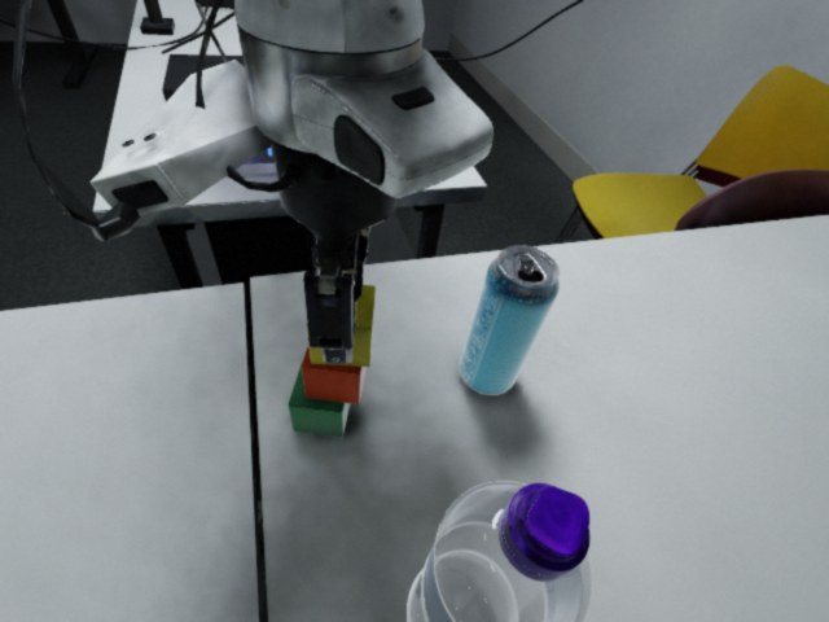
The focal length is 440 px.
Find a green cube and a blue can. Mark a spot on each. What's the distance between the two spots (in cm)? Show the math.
Green cube: at (312, 415), depth ≈ 40.1 cm
Blue can: at (491, 362), depth ≈ 43.3 cm
Offset in the image plane ≈ 17.6 cm
Depth offset = 43.3 − 40.1 = 3.2 cm
Distance = √(offset in the image plane² + depth offset²) = √(17.6² + 3.2²) = 17.9 cm
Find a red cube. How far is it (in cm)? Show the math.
Pixel: (332, 379)
Edge pixels: (301, 370), (363, 383)
Size in pixels = √((363 − 301)² + (383 − 370)²) = 63 px
Physical size ≈ 5.4 cm
Depth = focal length × physical size / size in pixels = 440 × 5.4 / 63 = 37.7 cm
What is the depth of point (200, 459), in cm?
40.1
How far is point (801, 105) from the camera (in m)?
1.130
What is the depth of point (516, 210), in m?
2.085
